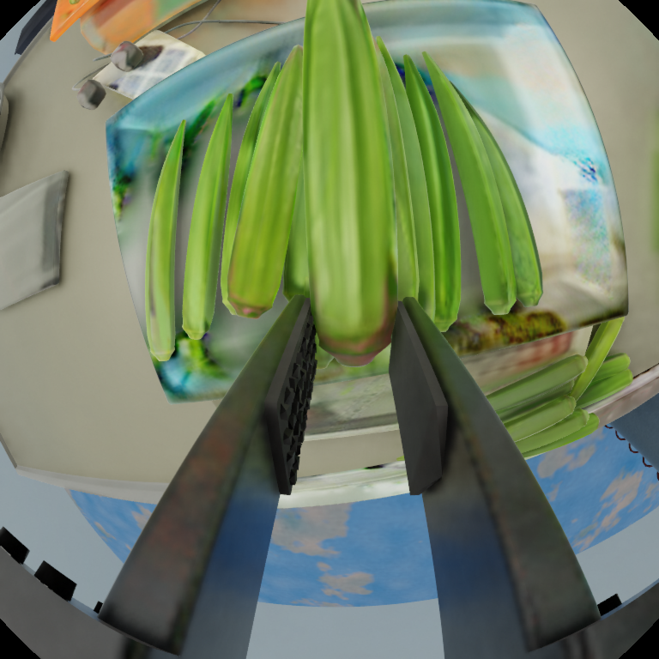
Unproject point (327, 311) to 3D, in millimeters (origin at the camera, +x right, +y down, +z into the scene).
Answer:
(-1, -5, 78)

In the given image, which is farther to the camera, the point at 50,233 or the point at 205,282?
the point at 50,233

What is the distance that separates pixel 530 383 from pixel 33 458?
114.0 cm

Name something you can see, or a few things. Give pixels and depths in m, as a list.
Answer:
- okra pod (338, 113): 0.063 m

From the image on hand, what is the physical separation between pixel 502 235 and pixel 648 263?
0.297 m

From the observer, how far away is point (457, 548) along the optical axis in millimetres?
31

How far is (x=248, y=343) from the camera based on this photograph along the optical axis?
0.191 m

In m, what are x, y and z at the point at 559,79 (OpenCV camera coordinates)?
(0.147, -0.160, 0.104)

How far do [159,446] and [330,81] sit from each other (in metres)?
0.462

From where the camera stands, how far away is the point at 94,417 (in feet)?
1.275

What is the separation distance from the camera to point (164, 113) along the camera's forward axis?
0.513 ft

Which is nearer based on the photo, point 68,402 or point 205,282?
point 205,282

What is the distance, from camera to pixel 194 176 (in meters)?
0.170

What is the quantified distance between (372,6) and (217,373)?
0.266 metres

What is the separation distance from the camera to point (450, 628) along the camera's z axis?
25 millimetres

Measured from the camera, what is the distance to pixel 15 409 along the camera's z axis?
48.1cm

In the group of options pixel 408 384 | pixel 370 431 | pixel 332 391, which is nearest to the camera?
pixel 408 384

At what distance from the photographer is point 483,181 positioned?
126 millimetres
